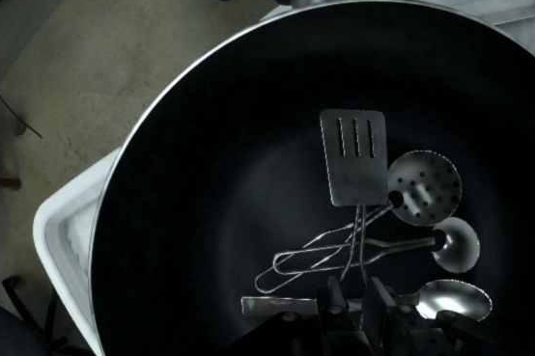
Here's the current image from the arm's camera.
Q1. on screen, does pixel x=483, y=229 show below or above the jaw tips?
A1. Pixel x=483, y=229 appears above the jaw tips in the picture.

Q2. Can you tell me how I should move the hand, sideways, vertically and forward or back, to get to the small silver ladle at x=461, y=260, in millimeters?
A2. About 80 mm right, 8 mm up and 25 mm forward.

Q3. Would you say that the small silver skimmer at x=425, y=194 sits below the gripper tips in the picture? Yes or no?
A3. No.

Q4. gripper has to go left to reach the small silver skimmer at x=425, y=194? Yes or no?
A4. no

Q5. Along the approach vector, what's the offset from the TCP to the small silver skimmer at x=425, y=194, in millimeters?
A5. That'd be 34 mm.

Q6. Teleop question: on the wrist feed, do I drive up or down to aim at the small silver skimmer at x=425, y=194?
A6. It has to go up to point at the small silver skimmer at x=425, y=194.

